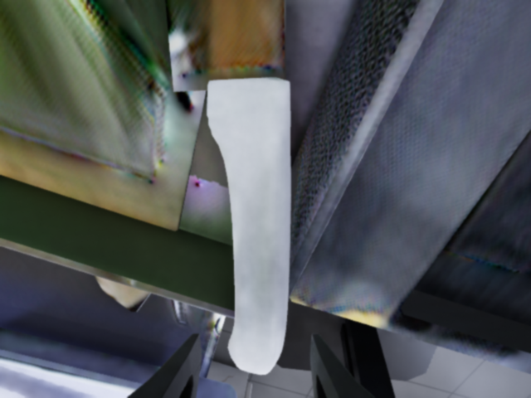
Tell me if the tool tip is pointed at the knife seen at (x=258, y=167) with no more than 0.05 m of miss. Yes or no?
No.
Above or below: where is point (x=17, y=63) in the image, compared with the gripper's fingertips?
Above.
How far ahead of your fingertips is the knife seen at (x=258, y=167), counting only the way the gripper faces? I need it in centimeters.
1.2
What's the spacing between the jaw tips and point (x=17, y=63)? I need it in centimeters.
17.5
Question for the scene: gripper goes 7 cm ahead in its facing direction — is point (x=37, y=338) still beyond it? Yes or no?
Yes.
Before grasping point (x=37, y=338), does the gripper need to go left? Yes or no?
Yes.
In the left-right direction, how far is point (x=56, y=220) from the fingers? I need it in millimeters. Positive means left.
113
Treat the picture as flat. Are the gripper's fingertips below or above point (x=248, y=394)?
Above.
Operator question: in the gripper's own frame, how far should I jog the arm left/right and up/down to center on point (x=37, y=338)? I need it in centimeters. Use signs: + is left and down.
(19.1, 9.9)
